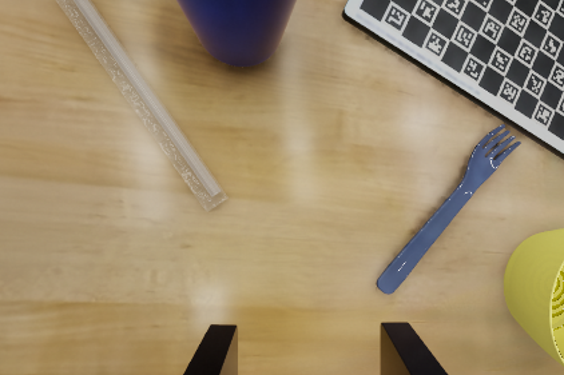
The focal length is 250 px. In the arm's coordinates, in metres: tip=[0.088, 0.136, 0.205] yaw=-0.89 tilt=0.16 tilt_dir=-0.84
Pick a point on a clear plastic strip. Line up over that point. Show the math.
Clear plastic strip: pixel (179, 151)
Spot straight below the gripper: (272, 241)
Offset right in the picture ≈ -0.065 m
Offset up in the picture ≈ 0.066 m
Picture right, in the arm's axes = (cos(yaw), sin(yaw)) = (cos(-0.89), sin(-0.89)) = (0.629, -0.777)
Picture up, in the arm's axes = (-sin(yaw), cos(yaw)) = (0.777, 0.629)
Move = offset right × picture right + offset up × picture up = -0.065 × (0.629, -0.777) + 0.066 × (0.777, 0.629) = (0.010, 0.092) m
Goal = tip + move = (0.088, 0.136) + (0.010, 0.092) = (0.098, 0.228) m
Distance to move = √(0.010² + 0.092²) = 0.093 m
Lined up before the move (within 0.02 m)? 0.093 ≥ 0.02, so no
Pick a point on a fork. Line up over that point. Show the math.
Fork: pixel (398, 270)
Spot straight below the gripper: (272, 241)
Offset right in the picture ≈ 0.102 m
Offset up in the picture ≈ -0.026 m
Picture right, in the arm's axes = (cos(yaw), sin(yaw)) = (cos(-0.89), sin(-0.89)) = (0.629, -0.777)
Picture up, in the arm's axes = (-sin(yaw), cos(yaw)) = (0.777, 0.629)
Move = offset right × picture right + offset up × picture up = 0.102 × (0.629, -0.777) + (-0.026) × (0.777, 0.629) = (0.044, -0.096) m
Goal = tip + move = (0.088, 0.136) + (0.044, -0.096) = (0.132, 0.040) m
Distance to move = √(0.044² + (-0.096)²) = 0.106 m
Lined up before the move (within 0.02 m)? 0.106 ≥ 0.02, so no
